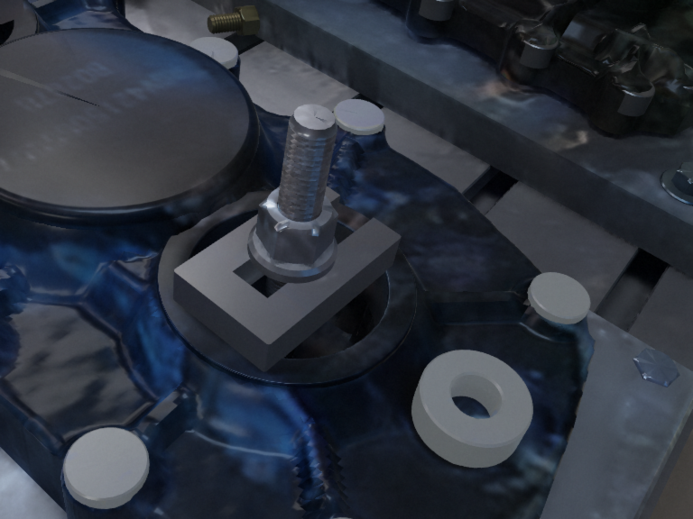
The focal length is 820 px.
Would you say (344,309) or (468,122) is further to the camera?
(468,122)

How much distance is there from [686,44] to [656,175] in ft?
0.313

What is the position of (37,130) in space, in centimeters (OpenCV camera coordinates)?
(-11.6, -4.9, 30.9)

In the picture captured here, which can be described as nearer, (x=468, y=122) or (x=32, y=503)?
(x=32, y=503)

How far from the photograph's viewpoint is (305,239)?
0.265m

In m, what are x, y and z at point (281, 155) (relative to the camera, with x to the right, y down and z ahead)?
(-0.030, -0.047, 0.372)

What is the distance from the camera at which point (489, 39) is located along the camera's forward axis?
516 millimetres

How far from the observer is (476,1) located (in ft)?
1.703

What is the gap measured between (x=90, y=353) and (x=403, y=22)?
35.1cm

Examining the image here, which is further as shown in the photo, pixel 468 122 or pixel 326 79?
pixel 326 79

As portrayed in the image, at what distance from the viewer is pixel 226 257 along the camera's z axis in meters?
0.277

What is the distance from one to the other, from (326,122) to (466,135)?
0.274 m

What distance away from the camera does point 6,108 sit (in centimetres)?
31.4

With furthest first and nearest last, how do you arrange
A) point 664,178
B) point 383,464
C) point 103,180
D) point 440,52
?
1. point 440,52
2. point 664,178
3. point 103,180
4. point 383,464

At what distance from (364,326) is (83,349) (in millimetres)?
115

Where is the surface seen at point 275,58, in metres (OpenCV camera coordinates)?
(-0.047, -0.135, 0.549)

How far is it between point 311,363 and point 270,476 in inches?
1.50

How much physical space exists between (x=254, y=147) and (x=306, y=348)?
3.43 inches

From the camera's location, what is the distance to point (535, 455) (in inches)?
11.18

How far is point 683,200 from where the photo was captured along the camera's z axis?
0.457 m

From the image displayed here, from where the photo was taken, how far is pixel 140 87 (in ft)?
1.106

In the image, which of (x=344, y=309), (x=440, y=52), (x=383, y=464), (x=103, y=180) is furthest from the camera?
(x=440, y=52)

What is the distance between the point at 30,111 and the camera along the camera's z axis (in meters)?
0.315
